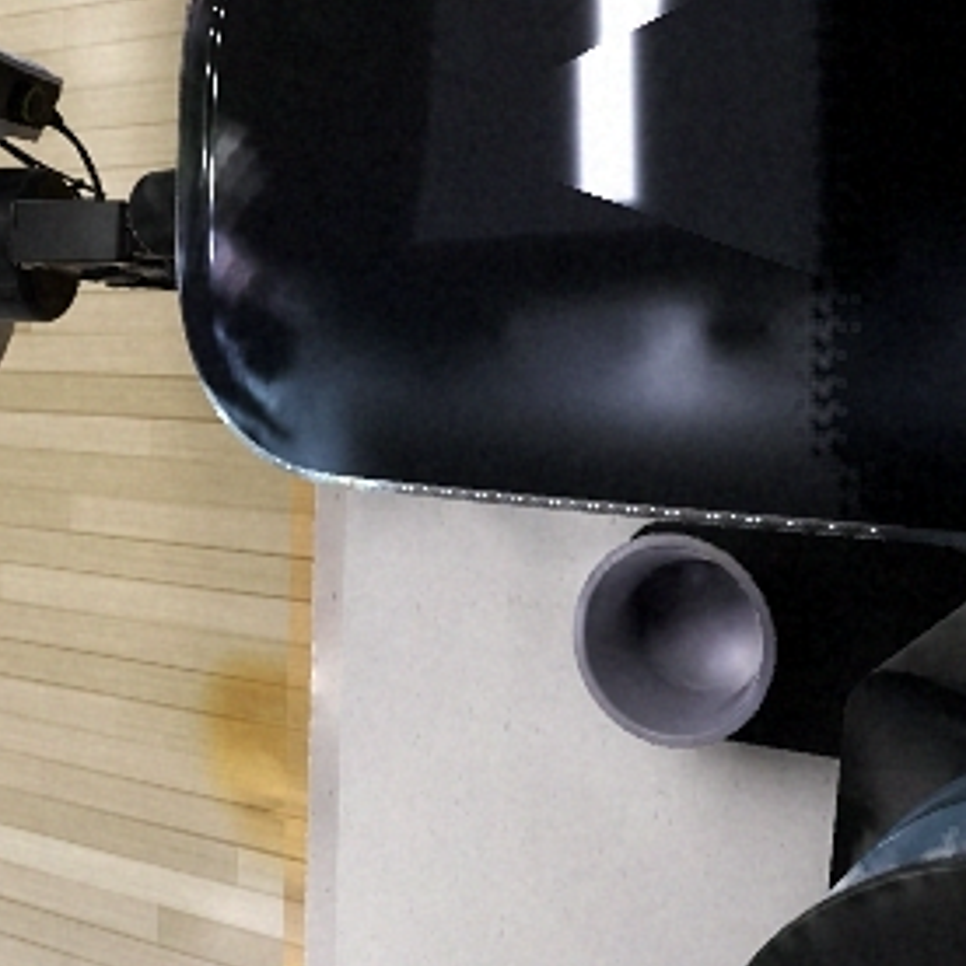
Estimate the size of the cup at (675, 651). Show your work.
True size ≈ 8.4 cm
Opposite edges: (675, 536), (675, 748)
Apparent size = 748 − 536 = 212 px
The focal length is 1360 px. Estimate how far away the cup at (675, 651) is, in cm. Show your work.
Distance from the camera = focal length × true size ÷ apparent size = 1360 × 8.4 ÷ 212 = 53.9 cm
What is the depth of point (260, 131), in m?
0.328
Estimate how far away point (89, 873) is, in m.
1.978
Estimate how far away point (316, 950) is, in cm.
71.3
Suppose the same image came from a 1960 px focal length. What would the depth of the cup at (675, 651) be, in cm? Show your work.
Distance from the camera = focal length × true size ÷ apparent size = 1960 × 8.4 ÷ 212 = 77.7 cm
